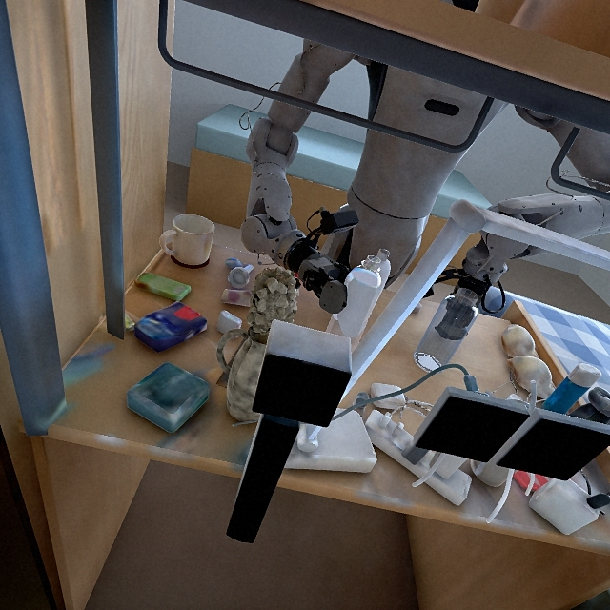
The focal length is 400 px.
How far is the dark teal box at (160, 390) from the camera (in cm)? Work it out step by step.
Physical size ~ 8.5 cm
Endpoints: (142, 379), (195, 411)
Apparent size = sqrt((195 - 142)**2 + (411 - 379)**2) = 62 px
Depth = focal length * physical size / apparent size = 400 * 8.5 / 62 = 54.8 cm
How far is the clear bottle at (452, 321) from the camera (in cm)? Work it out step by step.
Physical size ~ 17.5 cm
Endpoints: (426, 370), (470, 289)
Apparent size = sqrt((470 - 426)**2 + (370 - 289)**2) = 92 px
Depth = focal length * physical size / apparent size = 400 * 17.5 / 92 = 76.1 cm
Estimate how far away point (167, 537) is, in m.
1.113
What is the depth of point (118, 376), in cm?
58.5
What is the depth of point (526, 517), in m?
0.570
